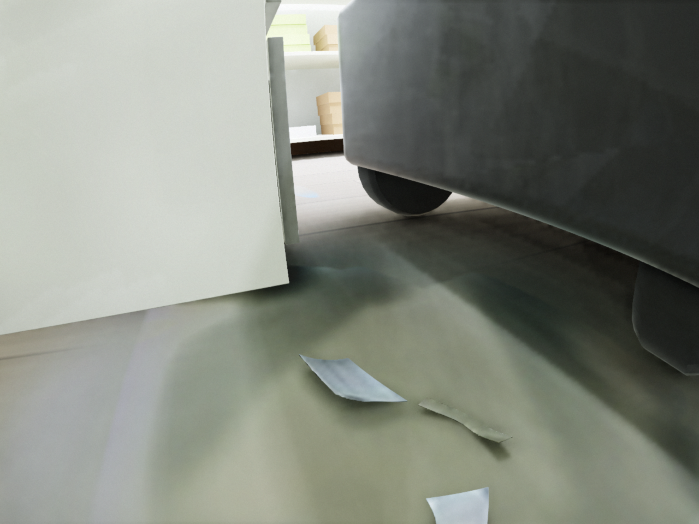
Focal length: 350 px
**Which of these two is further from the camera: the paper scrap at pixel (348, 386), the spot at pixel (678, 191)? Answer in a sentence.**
Checking the paper scrap at pixel (348, 386) against the spot at pixel (678, 191), the farther from the camera turns out to be the paper scrap at pixel (348, 386).

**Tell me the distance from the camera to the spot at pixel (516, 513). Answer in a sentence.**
The spot at pixel (516, 513) has a depth from the camera of 10.4 cm.

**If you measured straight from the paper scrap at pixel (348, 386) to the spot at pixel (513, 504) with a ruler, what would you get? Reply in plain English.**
Straight-line distance, the paper scrap at pixel (348, 386) to the spot at pixel (513, 504): 10.6 cm.

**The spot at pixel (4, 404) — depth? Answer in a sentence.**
The picture puts the spot at pixel (4, 404) at a depth of 14.8 cm.

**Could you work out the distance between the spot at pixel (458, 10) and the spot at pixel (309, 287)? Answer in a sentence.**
The actual distance between the spot at pixel (458, 10) and the spot at pixel (309, 287) is close to 25.8 cm.

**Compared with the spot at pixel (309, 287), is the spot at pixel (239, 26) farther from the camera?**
no

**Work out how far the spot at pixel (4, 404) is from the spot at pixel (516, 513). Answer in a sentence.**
The straight-line distance between the spot at pixel (4, 404) and the spot at pixel (516, 513) is 31.9 cm.

